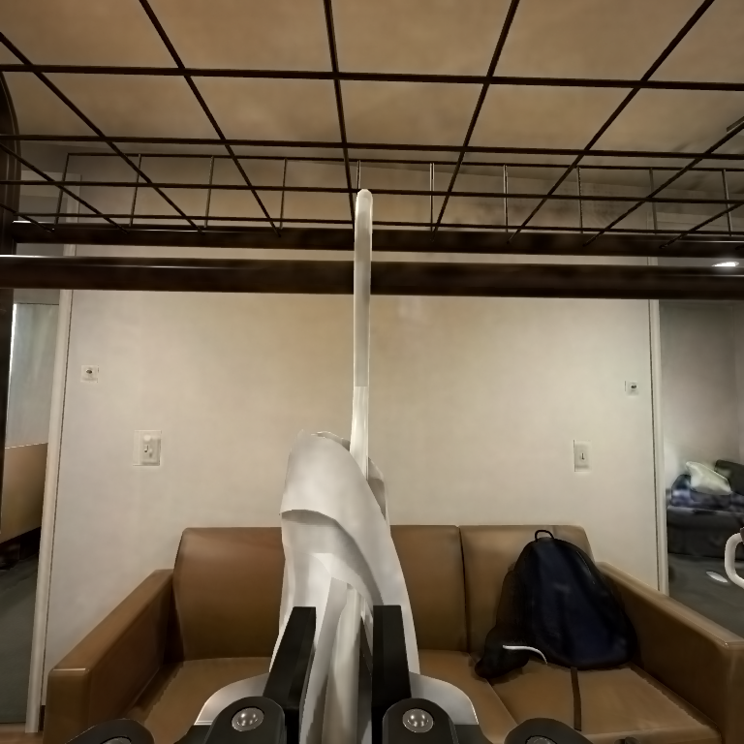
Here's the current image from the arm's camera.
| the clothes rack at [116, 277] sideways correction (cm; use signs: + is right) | -11.7 |
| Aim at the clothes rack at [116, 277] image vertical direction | up |
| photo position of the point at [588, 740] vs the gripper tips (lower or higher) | lower |
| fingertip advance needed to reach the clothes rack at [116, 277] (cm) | 8.9 |
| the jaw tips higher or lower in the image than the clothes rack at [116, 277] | lower |
